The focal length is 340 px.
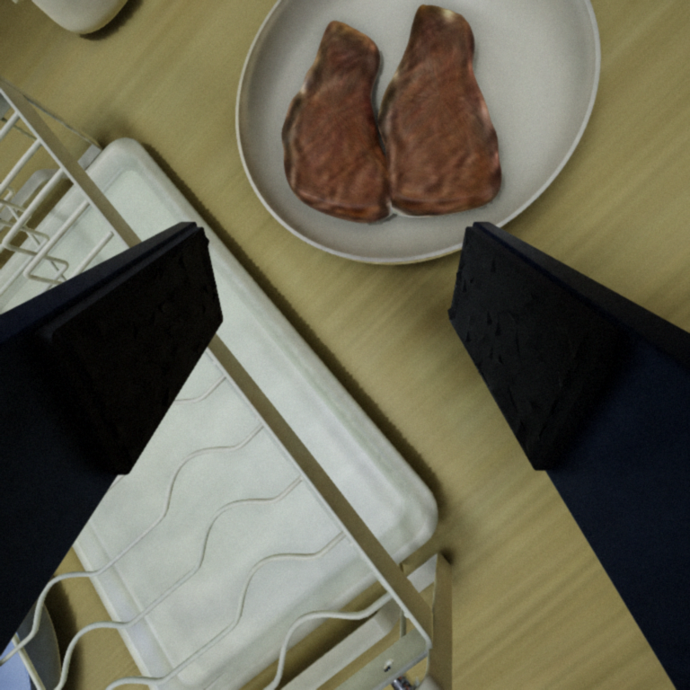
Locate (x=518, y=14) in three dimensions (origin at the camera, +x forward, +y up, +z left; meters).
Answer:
(0.210, 0.204, -0.108)

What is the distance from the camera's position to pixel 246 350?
0.24m

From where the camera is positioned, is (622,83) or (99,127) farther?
(99,127)

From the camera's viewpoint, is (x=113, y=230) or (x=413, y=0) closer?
(x=113, y=230)

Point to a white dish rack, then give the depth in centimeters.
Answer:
[402, 601], 14.0 centimeters

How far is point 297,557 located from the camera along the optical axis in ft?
0.57

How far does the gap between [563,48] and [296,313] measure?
0.23m

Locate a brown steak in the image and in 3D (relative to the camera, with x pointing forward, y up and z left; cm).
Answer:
[435,142], at (20.5, 12.2, -5.5)

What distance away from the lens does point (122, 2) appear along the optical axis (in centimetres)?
28.1

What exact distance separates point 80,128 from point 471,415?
401 millimetres

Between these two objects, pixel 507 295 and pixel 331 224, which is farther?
pixel 331 224

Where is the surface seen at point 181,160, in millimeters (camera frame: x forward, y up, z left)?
(274, 149, 132)

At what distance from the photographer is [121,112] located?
290mm

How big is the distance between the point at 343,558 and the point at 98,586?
187 millimetres

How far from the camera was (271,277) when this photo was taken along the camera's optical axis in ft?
0.82

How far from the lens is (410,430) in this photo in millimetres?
223

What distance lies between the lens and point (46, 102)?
31.0 cm

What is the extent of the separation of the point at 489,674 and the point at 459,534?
82mm

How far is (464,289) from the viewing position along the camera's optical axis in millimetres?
81
